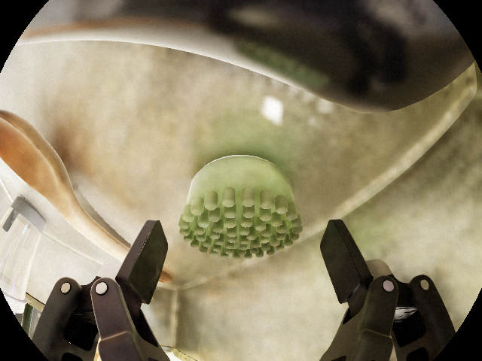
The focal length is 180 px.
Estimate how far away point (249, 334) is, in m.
0.130
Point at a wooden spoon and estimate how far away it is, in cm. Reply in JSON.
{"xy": [44, 178], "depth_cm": 8.0}
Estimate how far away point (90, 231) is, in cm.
11.6
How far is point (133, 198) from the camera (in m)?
0.115
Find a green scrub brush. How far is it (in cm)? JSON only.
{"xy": [260, 209], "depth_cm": 7.5}
